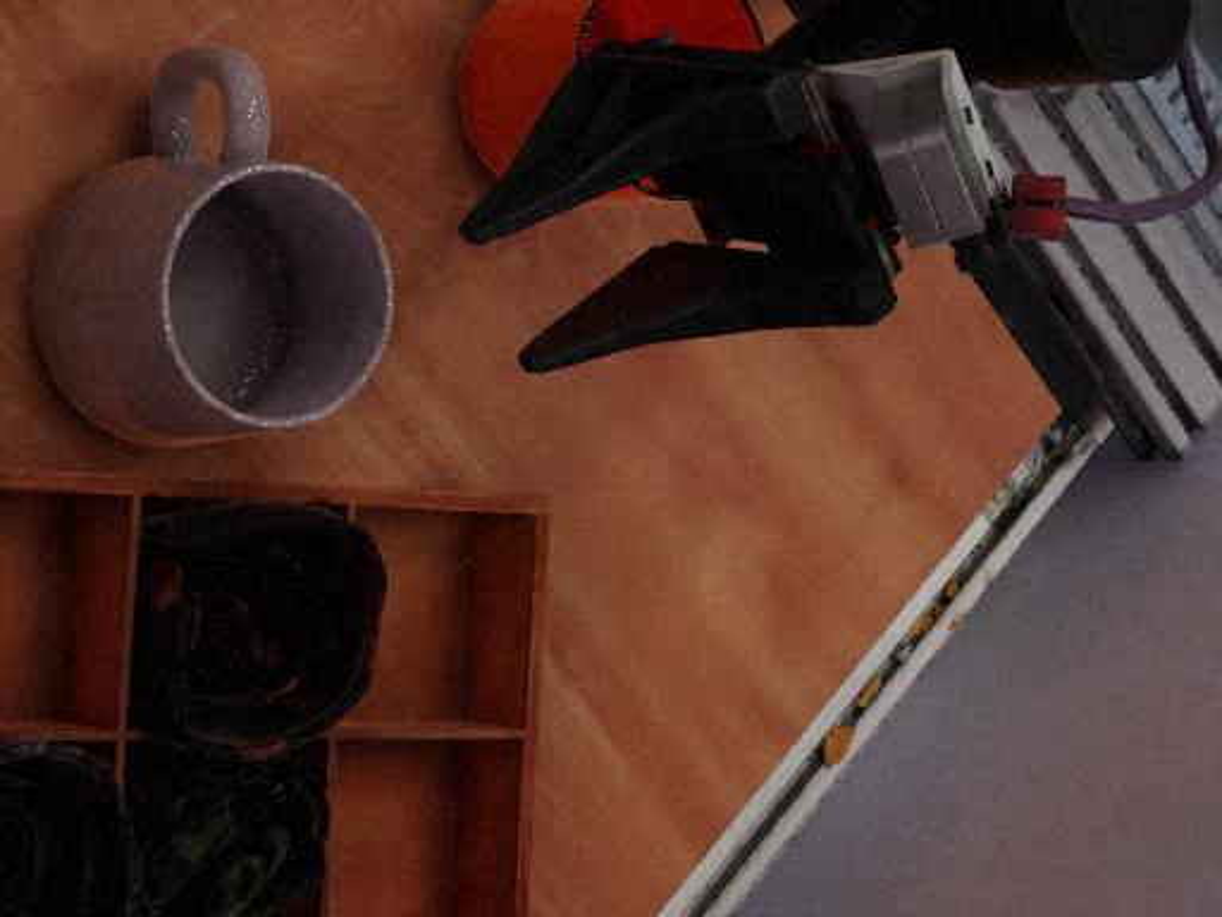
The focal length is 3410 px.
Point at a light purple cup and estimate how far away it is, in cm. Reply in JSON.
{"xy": [213, 347], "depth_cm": 121.7}
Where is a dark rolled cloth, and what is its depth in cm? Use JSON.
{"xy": [318, 591], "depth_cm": 120.0}
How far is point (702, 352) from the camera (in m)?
1.355
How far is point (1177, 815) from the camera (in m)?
1.324
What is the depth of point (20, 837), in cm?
113.8
